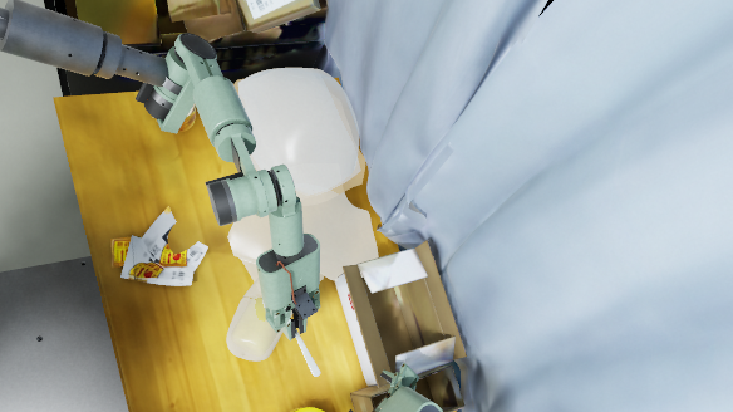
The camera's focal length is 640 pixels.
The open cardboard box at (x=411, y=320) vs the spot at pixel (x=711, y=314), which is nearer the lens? spot at pixel (x=711, y=314)
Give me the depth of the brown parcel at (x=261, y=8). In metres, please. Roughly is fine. 1.3
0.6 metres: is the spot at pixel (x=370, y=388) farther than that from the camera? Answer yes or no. yes
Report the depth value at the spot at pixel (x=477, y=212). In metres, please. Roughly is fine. 1.0
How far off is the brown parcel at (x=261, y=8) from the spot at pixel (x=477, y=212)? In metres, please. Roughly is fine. 0.6
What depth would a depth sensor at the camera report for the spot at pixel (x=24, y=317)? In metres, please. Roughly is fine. 1.4
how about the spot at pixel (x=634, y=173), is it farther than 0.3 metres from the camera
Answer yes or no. yes
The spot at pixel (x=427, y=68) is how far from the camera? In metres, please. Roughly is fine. 1.0
